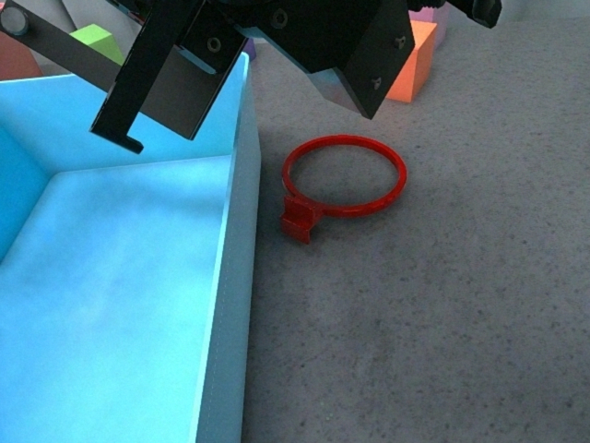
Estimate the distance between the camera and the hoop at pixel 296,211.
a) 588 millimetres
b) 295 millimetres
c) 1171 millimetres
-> b) 295 millimetres
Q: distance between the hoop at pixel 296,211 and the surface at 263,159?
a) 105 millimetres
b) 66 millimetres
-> a) 105 millimetres
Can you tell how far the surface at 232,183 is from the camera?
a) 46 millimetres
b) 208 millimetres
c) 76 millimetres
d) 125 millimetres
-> b) 208 millimetres
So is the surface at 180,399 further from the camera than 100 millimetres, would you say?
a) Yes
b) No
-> a) Yes
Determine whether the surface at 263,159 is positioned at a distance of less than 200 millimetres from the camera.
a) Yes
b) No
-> b) No
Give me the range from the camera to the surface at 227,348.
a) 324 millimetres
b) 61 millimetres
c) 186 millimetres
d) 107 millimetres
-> c) 186 millimetres
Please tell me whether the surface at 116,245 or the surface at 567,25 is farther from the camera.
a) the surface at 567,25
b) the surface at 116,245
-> a) the surface at 567,25
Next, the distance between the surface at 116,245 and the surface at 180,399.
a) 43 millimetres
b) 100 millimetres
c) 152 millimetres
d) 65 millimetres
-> c) 152 millimetres
